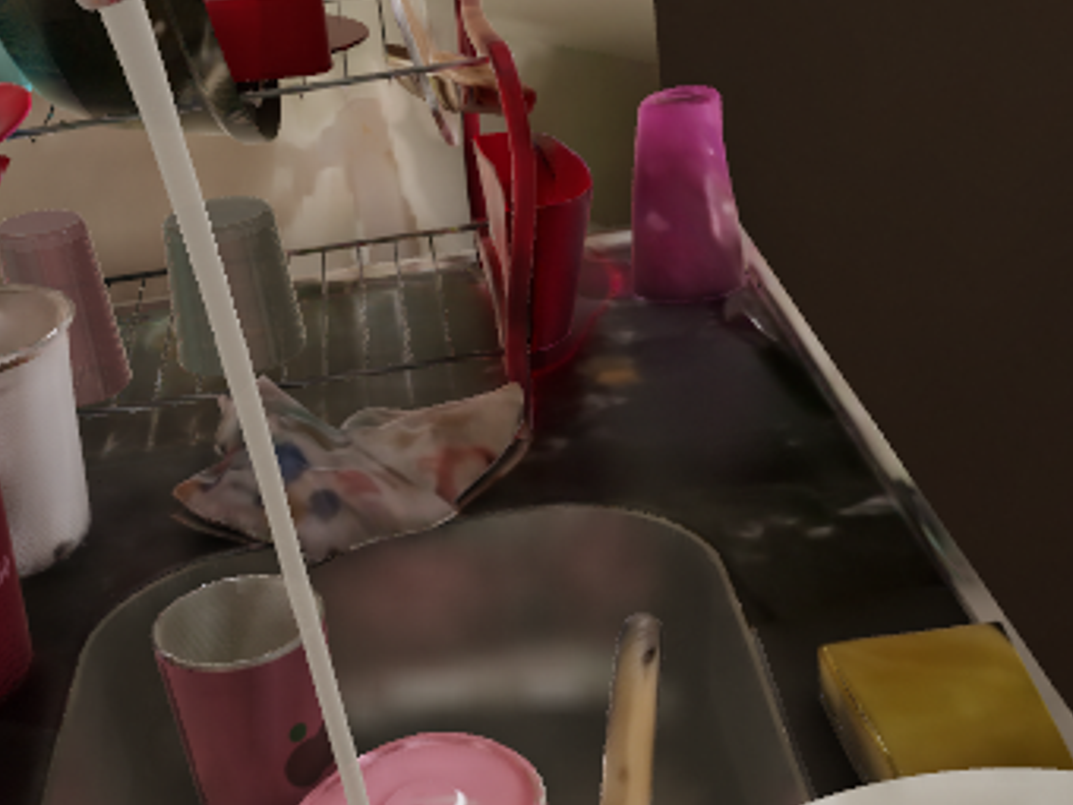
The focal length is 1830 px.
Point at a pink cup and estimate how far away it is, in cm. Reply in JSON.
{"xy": [676, 143], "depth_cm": 113.4}
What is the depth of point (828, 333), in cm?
139.1
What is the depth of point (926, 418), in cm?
146.2
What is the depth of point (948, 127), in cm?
137.5
